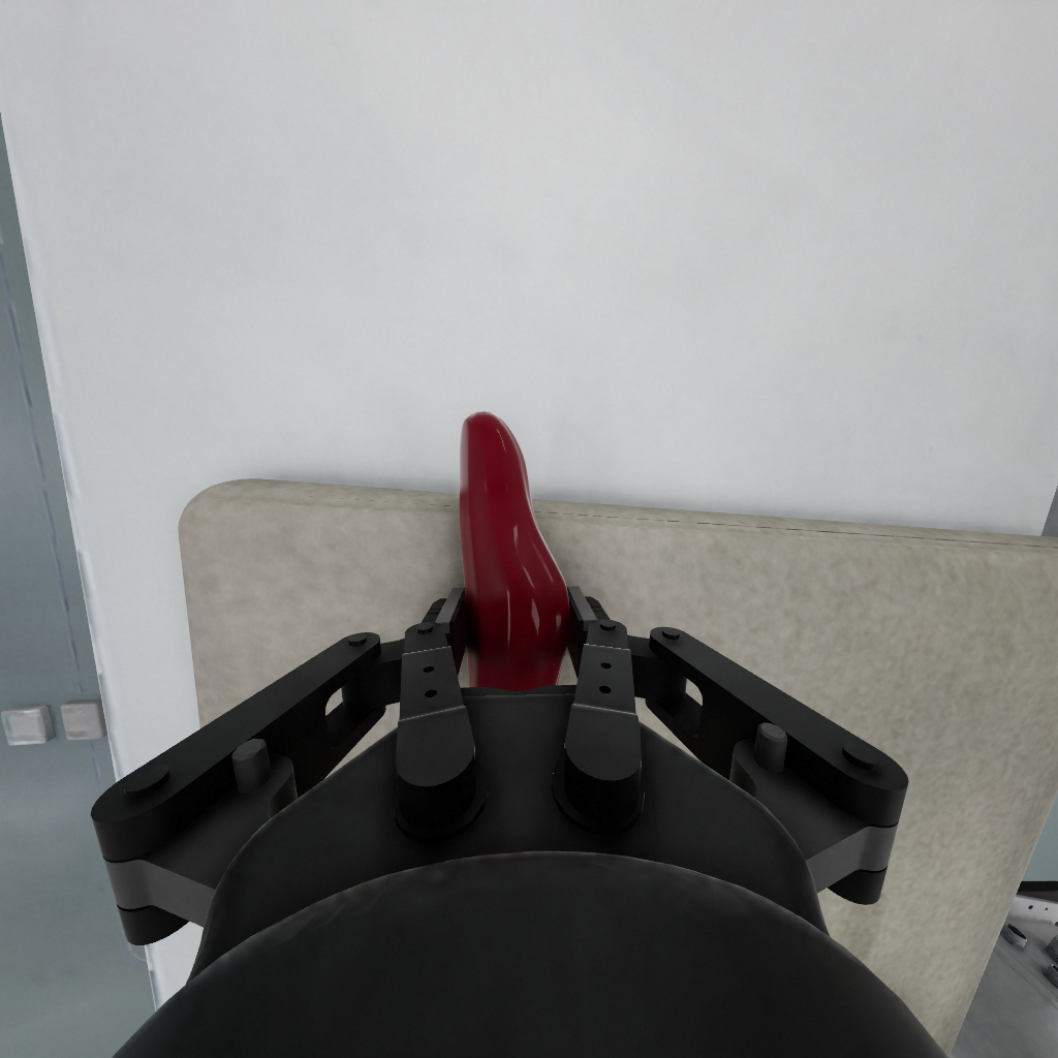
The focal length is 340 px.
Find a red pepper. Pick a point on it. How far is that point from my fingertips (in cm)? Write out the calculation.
Where the fingertips would meet: at (515, 614), depth ≈ 15.1 cm
Red pepper: at (510, 538), depth ≈ 12.5 cm
Forward = object depth − fingertip depth = 12.5 − 15.1 = -2.6 cm
Right of the fingertips ≈ -0.1 cm
Down from the fingertips ≈ -3.3 cm
Total distance = √(forward² + right² + down²) = √((-2.6)² + (-0.1)² + (-3.3)²) = 4.2 cm
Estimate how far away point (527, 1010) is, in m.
0.017
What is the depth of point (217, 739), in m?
0.066
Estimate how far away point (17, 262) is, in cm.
77.0
